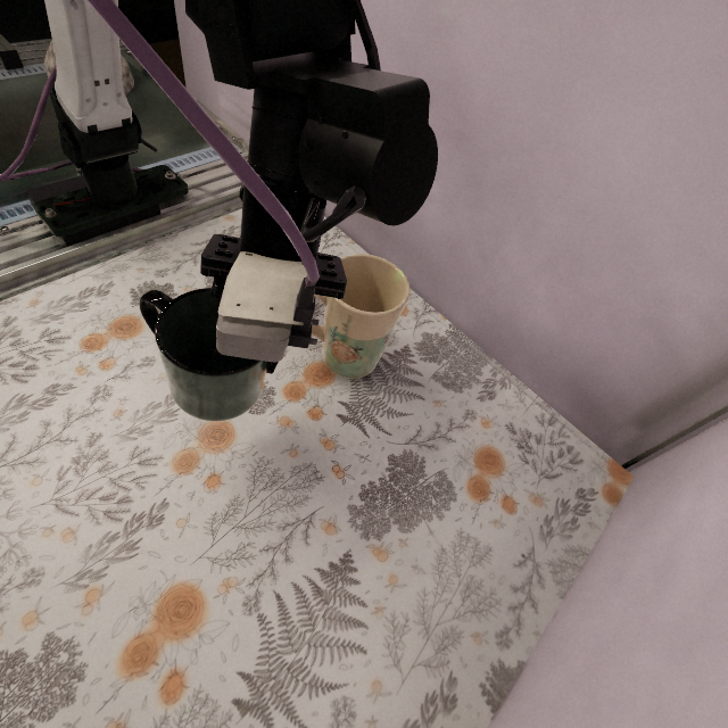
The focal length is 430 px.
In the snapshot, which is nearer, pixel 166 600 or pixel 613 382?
pixel 166 600

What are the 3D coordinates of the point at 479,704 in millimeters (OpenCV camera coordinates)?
(104, 307, 388)

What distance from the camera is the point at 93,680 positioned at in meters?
0.35

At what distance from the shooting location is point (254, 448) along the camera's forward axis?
1.594ft

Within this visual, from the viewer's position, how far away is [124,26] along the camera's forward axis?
0.391 feet

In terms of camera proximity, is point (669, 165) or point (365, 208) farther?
point (669, 165)

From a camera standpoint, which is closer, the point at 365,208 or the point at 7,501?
the point at 365,208

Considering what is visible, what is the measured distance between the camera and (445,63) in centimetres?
47.8

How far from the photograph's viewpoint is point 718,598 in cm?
27.1

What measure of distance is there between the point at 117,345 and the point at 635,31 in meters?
0.61

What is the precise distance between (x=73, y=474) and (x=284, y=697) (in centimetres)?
29.3

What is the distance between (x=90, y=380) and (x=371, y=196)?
1.420 ft

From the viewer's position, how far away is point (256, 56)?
23.2 cm

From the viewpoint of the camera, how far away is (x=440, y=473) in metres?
0.51

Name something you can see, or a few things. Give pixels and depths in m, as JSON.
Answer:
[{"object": "beige cup", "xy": [375, 299], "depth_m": 0.538}]

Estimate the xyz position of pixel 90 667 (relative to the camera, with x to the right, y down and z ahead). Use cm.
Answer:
(-22.6, 25.0, 35.6)

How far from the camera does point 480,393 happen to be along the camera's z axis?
586 millimetres

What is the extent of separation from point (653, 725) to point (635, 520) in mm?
251
